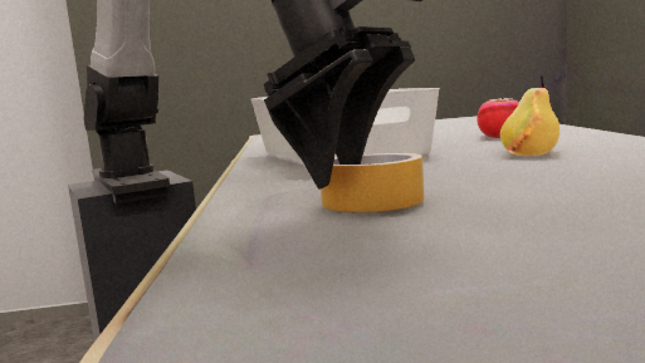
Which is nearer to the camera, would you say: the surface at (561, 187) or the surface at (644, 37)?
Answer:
surface at (561, 187)
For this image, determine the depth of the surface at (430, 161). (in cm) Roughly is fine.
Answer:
72
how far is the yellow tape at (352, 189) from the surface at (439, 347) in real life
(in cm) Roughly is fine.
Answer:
25
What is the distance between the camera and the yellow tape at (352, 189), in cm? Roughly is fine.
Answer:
47
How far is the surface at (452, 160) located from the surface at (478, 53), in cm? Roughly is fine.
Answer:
163
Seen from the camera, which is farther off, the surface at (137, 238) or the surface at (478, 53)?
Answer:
surface at (478, 53)
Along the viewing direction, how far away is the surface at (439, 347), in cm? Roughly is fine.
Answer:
23
